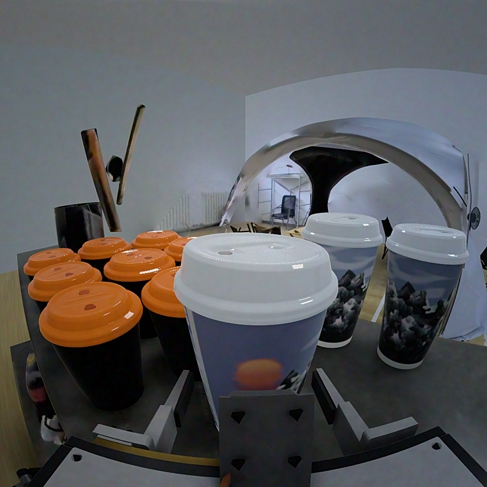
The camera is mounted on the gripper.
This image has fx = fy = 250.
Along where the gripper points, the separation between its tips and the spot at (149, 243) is 217 mm.
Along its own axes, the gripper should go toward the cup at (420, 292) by 152 mm to the right and 49 mm up.
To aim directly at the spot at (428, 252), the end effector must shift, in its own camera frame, up.
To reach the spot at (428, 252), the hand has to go right.
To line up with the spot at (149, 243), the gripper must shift left.
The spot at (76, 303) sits 141 mm from the gripper's fingertips.
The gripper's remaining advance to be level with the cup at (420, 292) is 30 mm.
